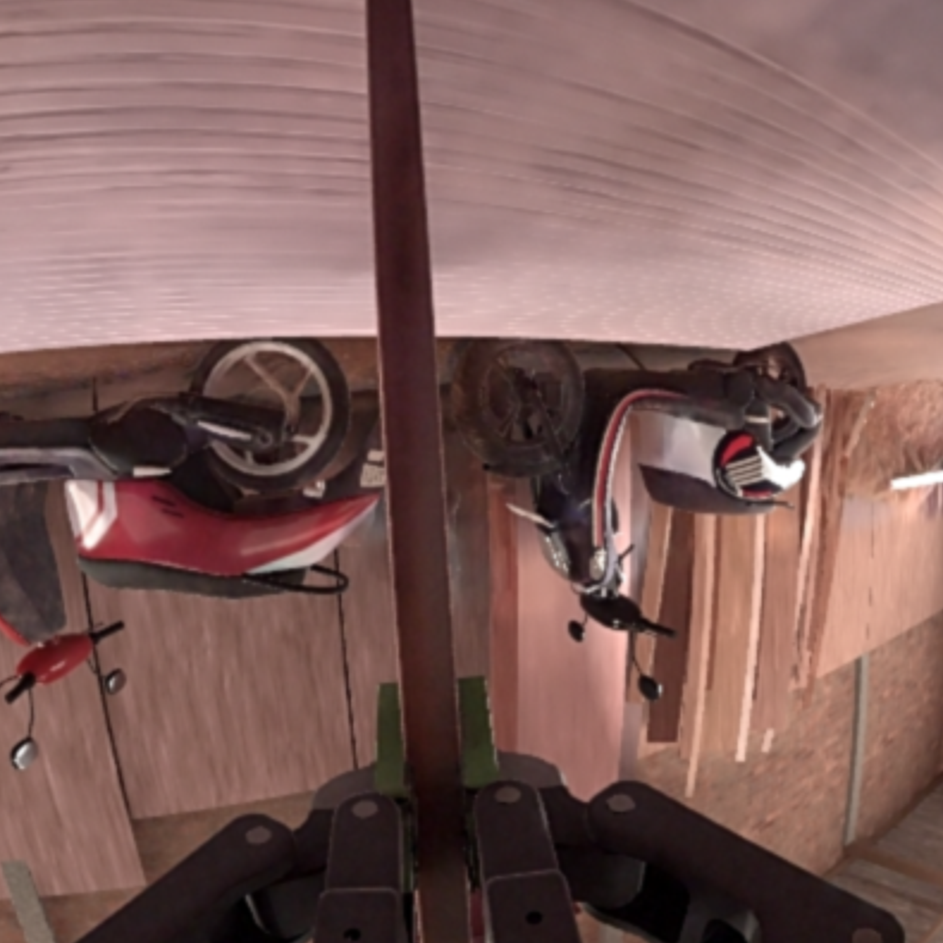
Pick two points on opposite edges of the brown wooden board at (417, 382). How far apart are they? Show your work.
Actual size ~ 1.1 cm
Endpoints: (379, 385), (438, 381)
Size in pixels = sqrt((438 - 379)**2 + (385 - 381)**2) = 59 px
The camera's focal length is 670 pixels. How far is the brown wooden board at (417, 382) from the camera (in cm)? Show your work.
Distance = focal length * actual size / size in pixels = 670 * 1.1 / 59 = 12.5 cm
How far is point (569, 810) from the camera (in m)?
0.11
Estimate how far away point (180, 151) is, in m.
0.34
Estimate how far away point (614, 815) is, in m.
0.10
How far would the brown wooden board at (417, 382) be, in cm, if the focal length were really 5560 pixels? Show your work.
Distance = focal length * actual size / size in pixels = 5560 * 1.1 / 59 = 103.7 cm
